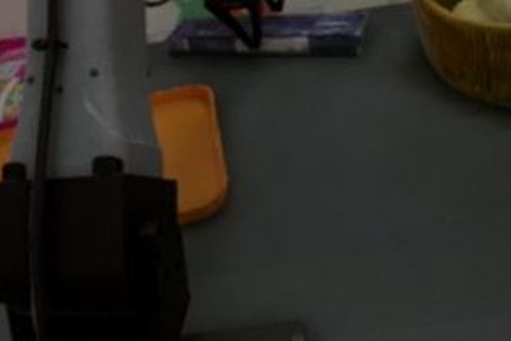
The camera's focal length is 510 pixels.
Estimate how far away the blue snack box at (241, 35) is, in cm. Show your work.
Physical size ≈ 26.5 cm
Edge pixels: (168, 35), (368, 35)
Size in pixels = 368 - 168 = 200 px
Distance from the camera = focal length * physical size / size in pixels = 510 * 26.5 / 200 = 67.6 cm
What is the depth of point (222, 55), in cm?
66.4
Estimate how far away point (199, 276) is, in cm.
38.9
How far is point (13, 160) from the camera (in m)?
0.243
